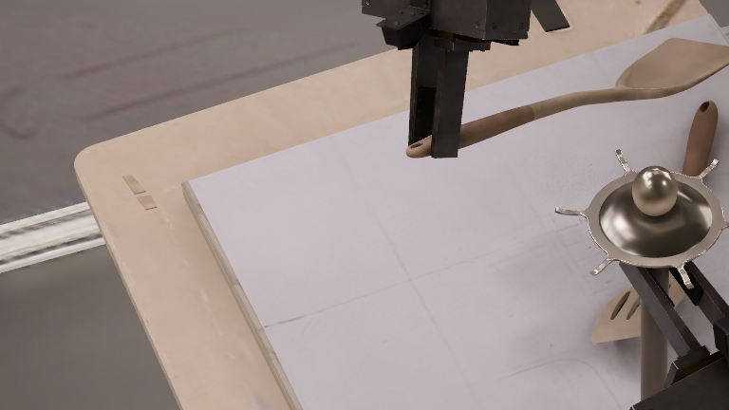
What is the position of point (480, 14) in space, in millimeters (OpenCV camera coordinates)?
(89, -145, 2056)

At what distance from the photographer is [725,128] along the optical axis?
7.788 ft

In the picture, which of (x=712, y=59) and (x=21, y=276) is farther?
(x=21, y=276)

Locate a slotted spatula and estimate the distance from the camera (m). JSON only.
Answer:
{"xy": [603, 331], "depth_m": 2.181}

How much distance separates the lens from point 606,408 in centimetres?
216.5

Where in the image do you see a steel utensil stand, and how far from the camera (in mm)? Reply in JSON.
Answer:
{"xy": [652, 201], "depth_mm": 1737}

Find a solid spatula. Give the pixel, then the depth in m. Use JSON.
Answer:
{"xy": [686, 58], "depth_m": 2.301}

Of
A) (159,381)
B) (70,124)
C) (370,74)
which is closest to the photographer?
(370,74)

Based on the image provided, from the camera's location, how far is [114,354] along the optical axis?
121.44 inches

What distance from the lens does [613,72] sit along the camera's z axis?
7.990ft

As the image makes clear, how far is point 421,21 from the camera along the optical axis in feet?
6.95

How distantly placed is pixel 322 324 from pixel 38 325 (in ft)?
3.08

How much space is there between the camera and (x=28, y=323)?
3.13 metres

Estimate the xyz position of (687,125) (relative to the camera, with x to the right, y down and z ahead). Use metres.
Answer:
(0.286, -0.070, 2.380)

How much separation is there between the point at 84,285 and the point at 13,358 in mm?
132

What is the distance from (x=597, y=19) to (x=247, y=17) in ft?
3.36

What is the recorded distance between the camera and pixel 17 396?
10.011ft

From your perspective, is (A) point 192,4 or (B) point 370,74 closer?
(B) point 370,74

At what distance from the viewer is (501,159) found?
2.37 m

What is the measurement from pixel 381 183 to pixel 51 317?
2.857 feet
